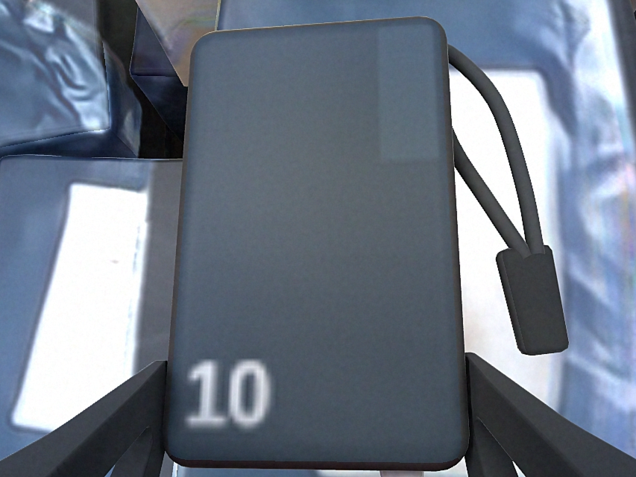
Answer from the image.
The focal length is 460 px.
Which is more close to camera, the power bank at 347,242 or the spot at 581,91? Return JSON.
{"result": "power bank at 347,242"}
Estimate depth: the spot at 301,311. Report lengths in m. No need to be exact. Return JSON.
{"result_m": 0.10}
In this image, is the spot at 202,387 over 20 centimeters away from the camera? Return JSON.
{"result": false}
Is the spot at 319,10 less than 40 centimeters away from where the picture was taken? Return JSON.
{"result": true}
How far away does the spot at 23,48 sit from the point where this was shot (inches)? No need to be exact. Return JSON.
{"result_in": 17}
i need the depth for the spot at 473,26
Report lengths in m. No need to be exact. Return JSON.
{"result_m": 0.25}
